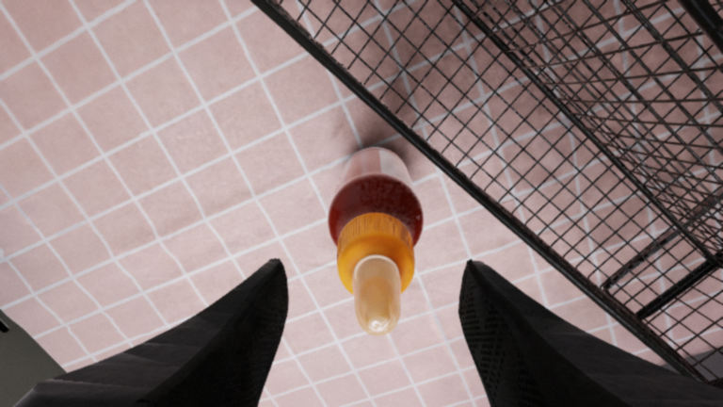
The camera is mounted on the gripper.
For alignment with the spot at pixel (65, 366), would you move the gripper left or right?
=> Left.
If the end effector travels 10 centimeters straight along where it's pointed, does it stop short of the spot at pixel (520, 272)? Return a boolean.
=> True
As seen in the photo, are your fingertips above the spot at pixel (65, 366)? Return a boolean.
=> True.
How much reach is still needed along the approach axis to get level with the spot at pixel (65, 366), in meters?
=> ~0.144 meters.
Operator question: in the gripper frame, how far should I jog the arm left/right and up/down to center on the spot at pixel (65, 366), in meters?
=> 0.308 meters left and 0.207 meters down.
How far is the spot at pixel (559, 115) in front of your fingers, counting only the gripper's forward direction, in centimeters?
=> ~14.6 centimeters.
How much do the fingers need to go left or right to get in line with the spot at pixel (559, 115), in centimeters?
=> 13.6 centimeters right.
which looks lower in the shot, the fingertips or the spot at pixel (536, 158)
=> The fingertips.
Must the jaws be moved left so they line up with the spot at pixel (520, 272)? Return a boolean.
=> False
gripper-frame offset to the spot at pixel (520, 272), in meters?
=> 0.129 meters right, 0.088 meters down and 0.142 meters forward.
